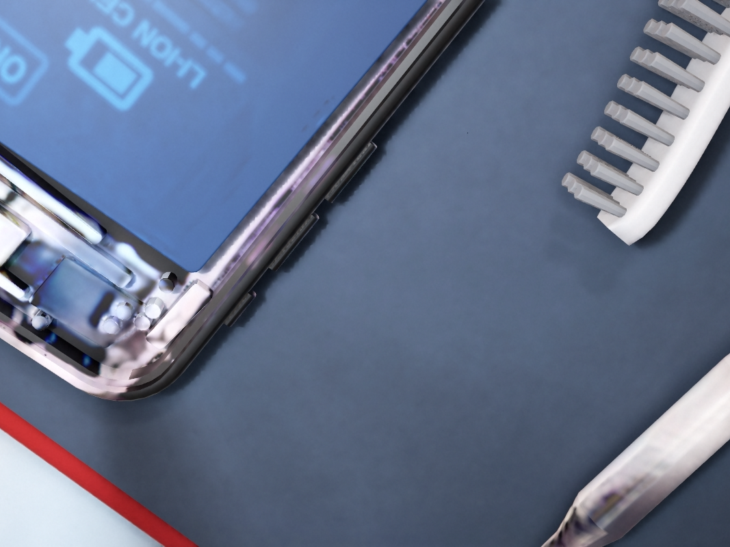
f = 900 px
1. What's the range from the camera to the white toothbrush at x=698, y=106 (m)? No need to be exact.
0.12 meters
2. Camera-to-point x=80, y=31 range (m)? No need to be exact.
0.12 meters
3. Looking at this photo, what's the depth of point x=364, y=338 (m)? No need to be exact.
0.14 meters
